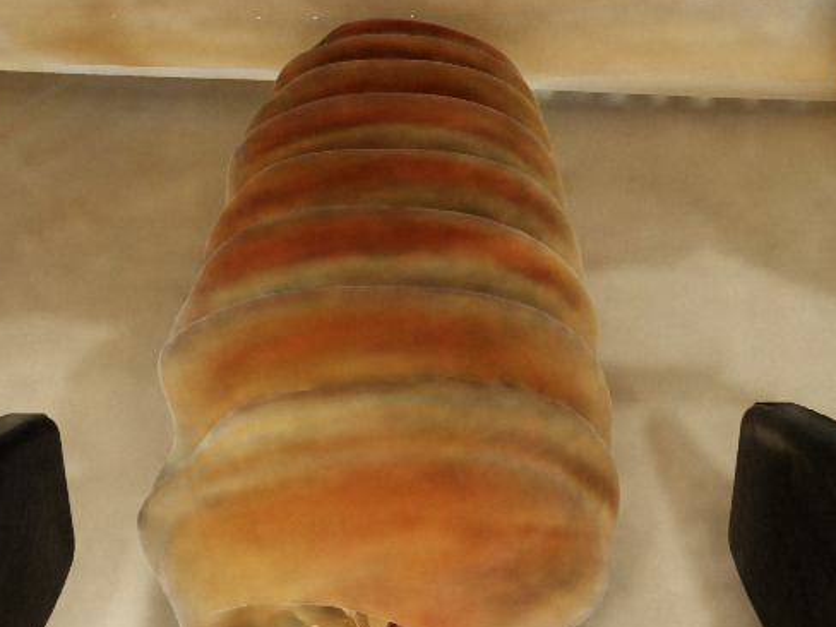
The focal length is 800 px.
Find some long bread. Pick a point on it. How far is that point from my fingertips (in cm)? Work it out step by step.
Where the fingertips would meet: pixel (402, 475), depth ≈ 10.1 cm
Long bread: pixel (403, 557), depth ≈ 8.3 cm
Ahead = object depth − fingertip depth = 8.3 − 10.1 = -1.8 cm
Right of the fingertips ≈ 0.0 cm
Down from the fingertips ≈ 0.4 cm
Total distance = √(ahead² + right² + down²) = √((-1.8)² + 0.0² + 0.4²) = 1.8 cm
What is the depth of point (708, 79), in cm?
23.1
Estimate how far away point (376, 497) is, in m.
0.084
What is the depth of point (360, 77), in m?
0.153
